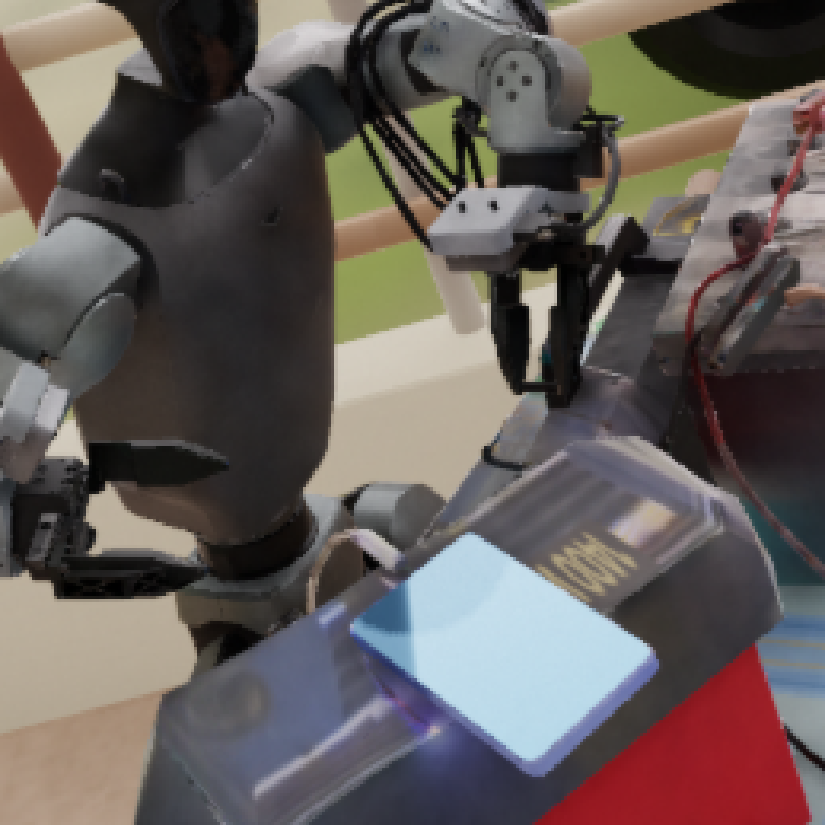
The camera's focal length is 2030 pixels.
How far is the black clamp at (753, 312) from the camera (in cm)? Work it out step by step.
Physical size: about 7.4 cm
Opposite edges: (705, 356), (799, 271)
Size in the image = sqrt((799 - 705)^2 + (356 - 271)^2) = 127 px
Distance from the camera = focal length * physical size / size in the image = 2030 * 7.4 / 127 = 118.3 cm
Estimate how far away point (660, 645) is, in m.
1.004
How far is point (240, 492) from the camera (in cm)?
141.9
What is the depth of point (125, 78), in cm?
129.1
